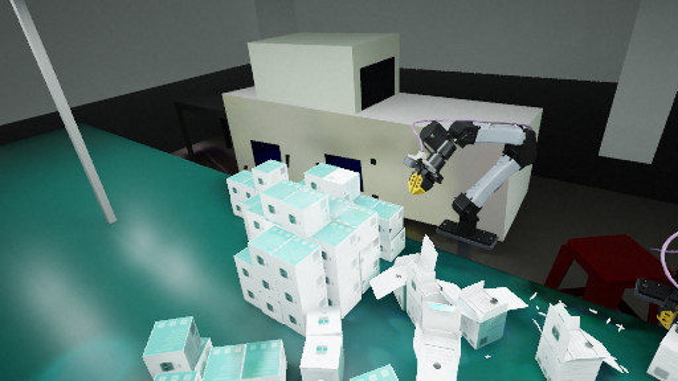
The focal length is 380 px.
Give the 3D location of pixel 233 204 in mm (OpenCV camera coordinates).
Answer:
(-452, 60, 1623)

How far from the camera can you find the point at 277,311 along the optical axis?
108.0cm

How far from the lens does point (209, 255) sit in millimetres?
1405

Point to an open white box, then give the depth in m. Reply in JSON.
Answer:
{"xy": [558, 352], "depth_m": 0.832}

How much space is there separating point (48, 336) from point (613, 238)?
2156 mm

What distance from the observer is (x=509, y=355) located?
95.3 centimetres

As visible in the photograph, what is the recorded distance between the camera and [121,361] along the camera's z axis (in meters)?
1.020

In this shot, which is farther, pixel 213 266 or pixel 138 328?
pixel 213 266

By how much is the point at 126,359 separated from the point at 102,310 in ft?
0.833

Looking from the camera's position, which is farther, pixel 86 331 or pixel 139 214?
pixel 139 214

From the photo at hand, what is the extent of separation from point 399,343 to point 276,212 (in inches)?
19.22

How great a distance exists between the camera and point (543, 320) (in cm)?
103.8

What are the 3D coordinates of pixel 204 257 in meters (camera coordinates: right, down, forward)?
(-0.498, 0.248, 1.400)

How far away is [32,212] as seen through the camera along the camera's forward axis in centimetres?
180.7

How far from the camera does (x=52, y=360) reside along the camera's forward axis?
1.040m

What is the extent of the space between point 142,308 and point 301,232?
1.972 ft

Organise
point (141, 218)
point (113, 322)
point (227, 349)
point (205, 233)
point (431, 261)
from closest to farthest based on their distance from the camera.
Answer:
1. point (227, 349)
2. point (431, 261)
3. point (113, 322)
4. point (205, 233)
5. point (141, 218)

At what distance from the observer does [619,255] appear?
1570 mm
